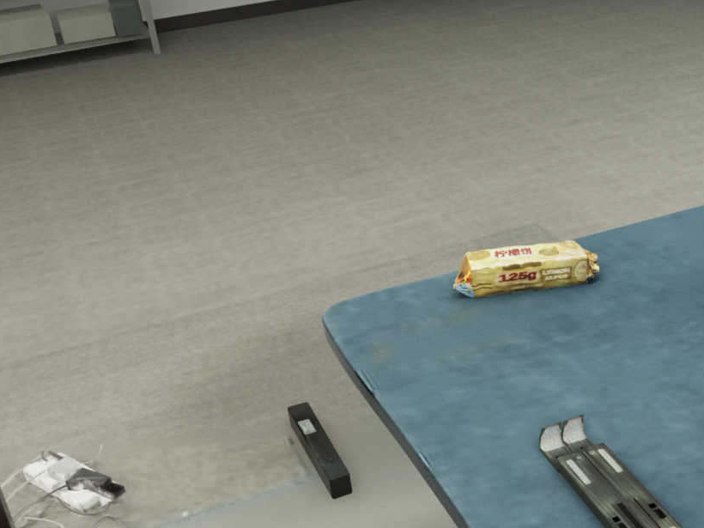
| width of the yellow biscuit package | 0.07 meters |
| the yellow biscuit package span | 0.21 meters |
